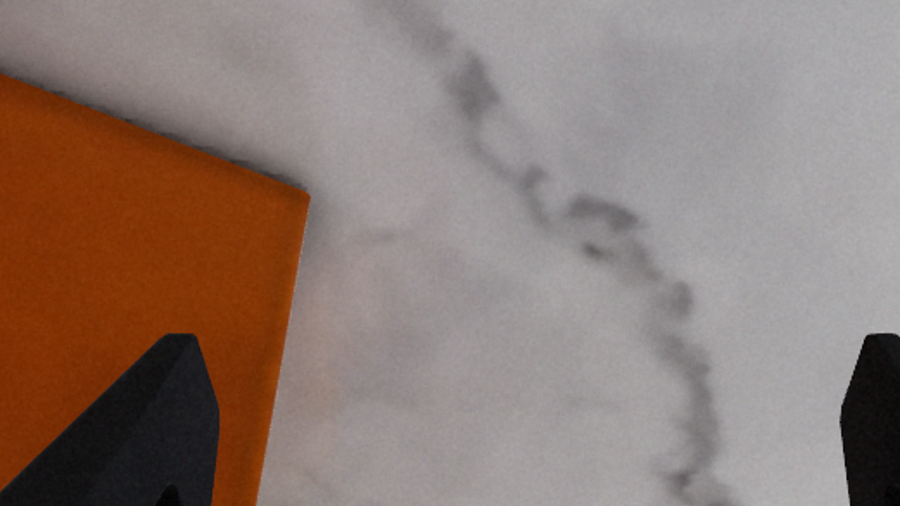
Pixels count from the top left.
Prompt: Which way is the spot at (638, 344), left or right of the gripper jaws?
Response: Easy: right.

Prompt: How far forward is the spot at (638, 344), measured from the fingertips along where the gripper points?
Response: 11.8 cm ahead.

